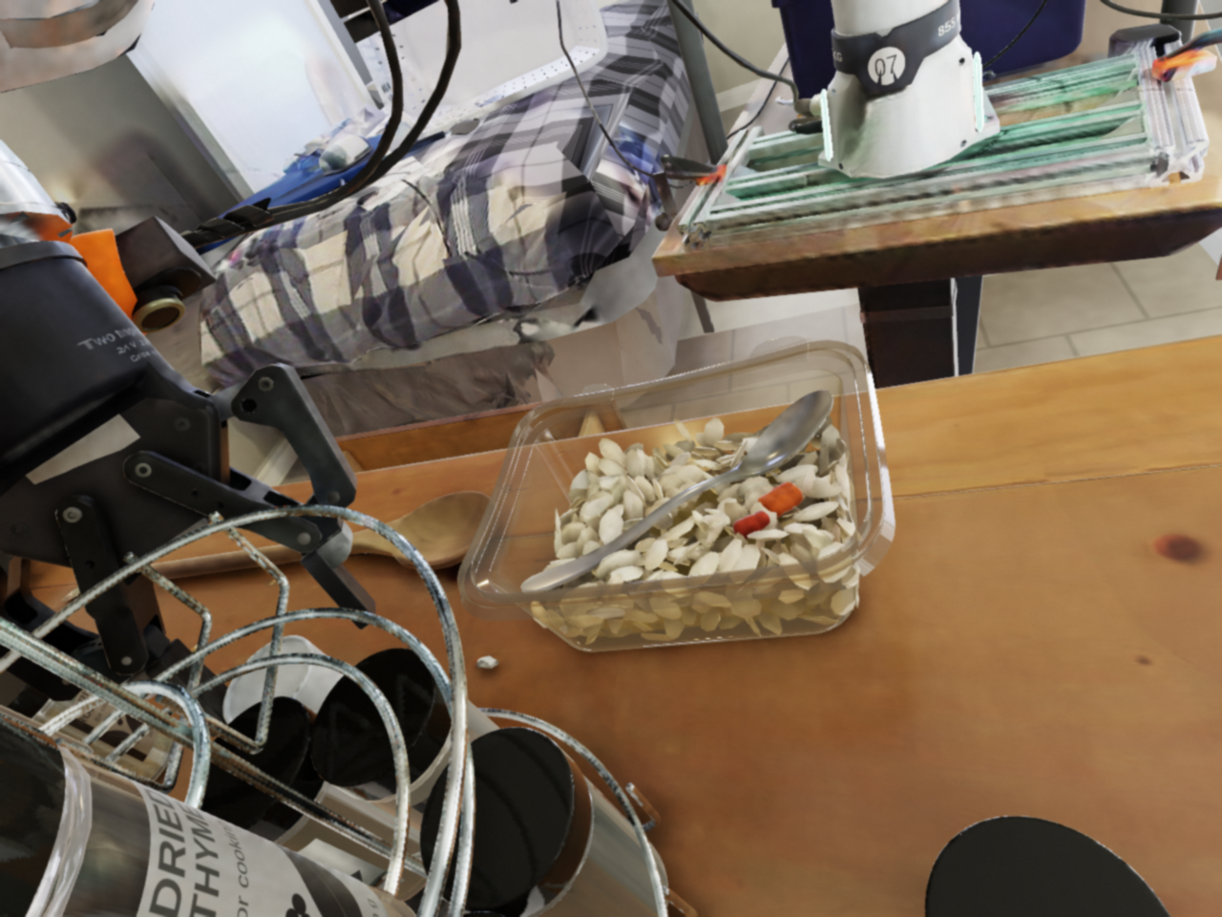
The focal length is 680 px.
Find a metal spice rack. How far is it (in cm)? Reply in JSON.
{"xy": [128, 694], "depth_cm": 12.9}
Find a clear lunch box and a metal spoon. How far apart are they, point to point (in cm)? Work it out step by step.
Clear lunch box: pixel (818, 594), depth ≈ 26.5 cm
Metal spoon: pixel (804, 425), depth ≈ 32.4 cm
Difference across the image ≈ 7.0 cm
Depth difference = 32.4 - 26.5 = 5.9 cm
Straight-line distance = sqrt(difference across the image^2 + depth difference^2) = sqrt(7.0^2 + 5.9^2) = 9.2 cm
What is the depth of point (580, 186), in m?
1.627
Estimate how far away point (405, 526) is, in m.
0.434
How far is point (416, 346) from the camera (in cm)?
193.4
